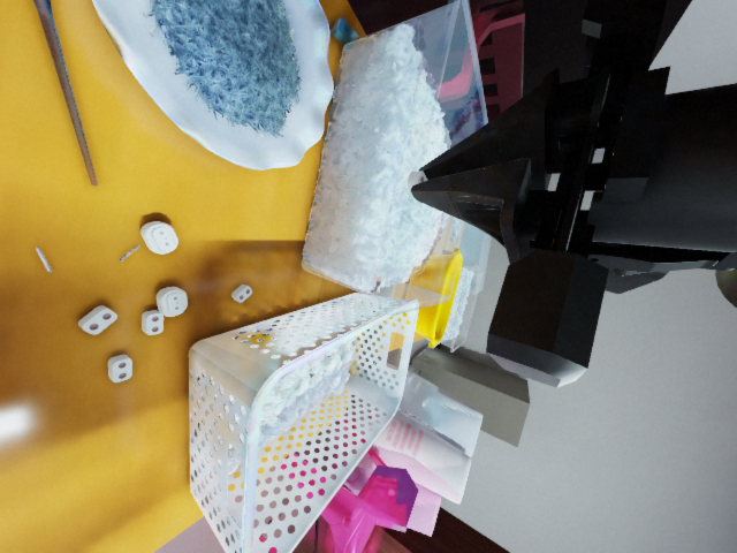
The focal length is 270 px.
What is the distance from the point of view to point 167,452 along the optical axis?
0.793 feet

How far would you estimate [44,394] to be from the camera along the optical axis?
0.166m

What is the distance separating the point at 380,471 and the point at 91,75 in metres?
1.499

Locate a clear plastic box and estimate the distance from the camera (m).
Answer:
[351,227], 0.287 m

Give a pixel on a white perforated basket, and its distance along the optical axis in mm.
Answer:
[229, 360], 208 mm

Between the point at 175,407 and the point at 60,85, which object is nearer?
the point at 60,85

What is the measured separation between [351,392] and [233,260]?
32.3 cm

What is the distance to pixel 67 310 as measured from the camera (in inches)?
6.53

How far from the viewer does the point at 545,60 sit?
1.144m

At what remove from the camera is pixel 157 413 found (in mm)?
226

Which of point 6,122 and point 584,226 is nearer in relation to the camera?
point 584,226

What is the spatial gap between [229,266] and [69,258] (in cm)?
10.4

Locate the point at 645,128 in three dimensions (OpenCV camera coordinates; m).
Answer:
(0.095, -0.051, 0.091)

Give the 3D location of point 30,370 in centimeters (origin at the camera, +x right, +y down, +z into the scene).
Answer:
(-20.2, 5.6, 15.8)

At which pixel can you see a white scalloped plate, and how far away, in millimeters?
(124, 24), 148 millimeters

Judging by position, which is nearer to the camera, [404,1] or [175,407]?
[175,407]

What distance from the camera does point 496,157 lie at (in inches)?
5.56

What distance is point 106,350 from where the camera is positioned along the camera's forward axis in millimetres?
187

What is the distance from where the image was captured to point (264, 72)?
21.9 cm

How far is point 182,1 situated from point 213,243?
0.162 meters
